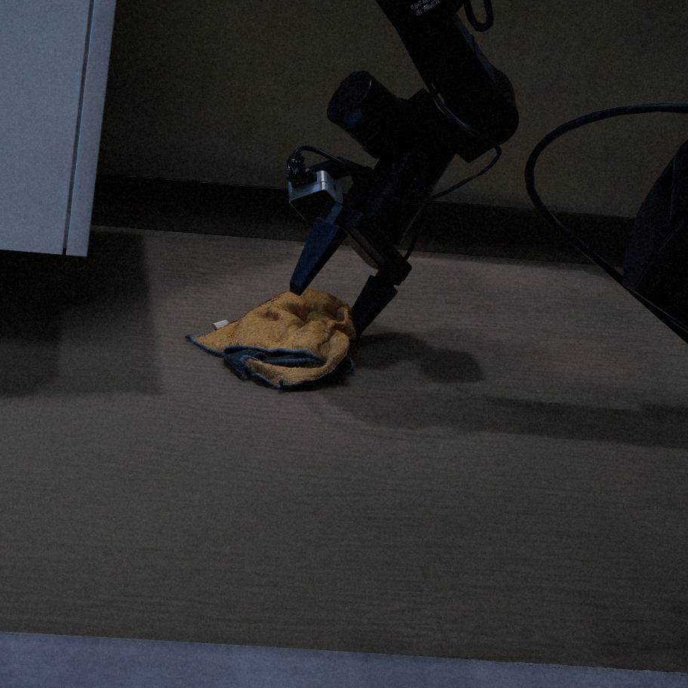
Let me know the depth of the orange cloth near (289, 340). Measure in feet.
Answer:
5.9
Estimate how far the orange cloth near (289, 340) lies from point (225, 486) in the physical scene. Measure in feet.
Answer:
0.9
What distance is point (333, 334) from the camera at, in feet?
Answer:
5.9
How far does the camera sit from point (205, 182), in feet?
Answer:
7.0
does point (124, 260) sit closer to the lens than point (225, 486) does
Answer:
Nope
